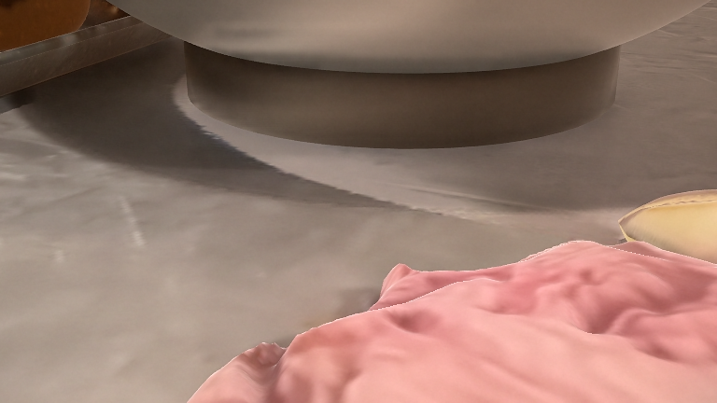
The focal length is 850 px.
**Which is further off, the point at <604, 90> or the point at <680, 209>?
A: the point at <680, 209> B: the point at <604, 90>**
B

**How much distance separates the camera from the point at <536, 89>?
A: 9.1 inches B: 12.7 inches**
B

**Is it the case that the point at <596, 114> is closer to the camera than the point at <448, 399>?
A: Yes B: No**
B

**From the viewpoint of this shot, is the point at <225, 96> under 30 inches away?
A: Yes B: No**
A

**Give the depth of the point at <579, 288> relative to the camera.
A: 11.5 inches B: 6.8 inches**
B

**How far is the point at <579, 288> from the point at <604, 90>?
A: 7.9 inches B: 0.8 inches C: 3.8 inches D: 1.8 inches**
A

